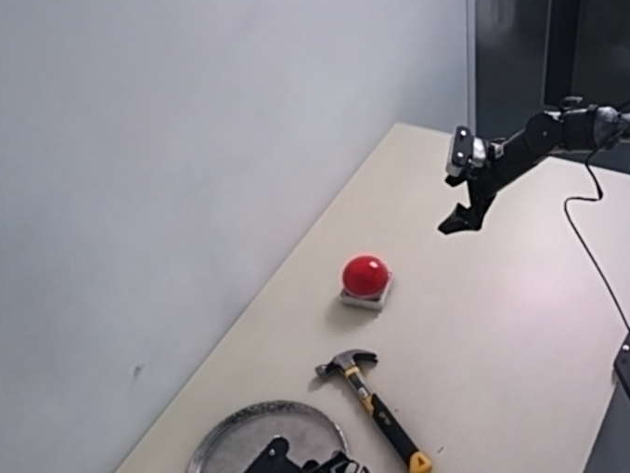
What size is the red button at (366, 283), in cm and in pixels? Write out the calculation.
Real size ≈ 9.9 cm
Endpoints: (362, 306), (372, 255)
Apparent size = √((372 - 362)² + (306 - 255)²) = 52 px
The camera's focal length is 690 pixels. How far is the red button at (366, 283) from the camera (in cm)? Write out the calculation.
Distance from the camera = focal length × real size / apparent size = 690 × 9.9 / 52 = 131.4 cm
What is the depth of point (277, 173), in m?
1.306
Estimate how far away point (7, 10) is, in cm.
75.2
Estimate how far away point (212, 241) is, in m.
1.192
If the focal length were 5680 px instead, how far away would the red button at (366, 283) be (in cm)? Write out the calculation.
Distance from the camera = focal length × real size / apparent size = 5680 × 9.9 / 52 = 1081.4 cm
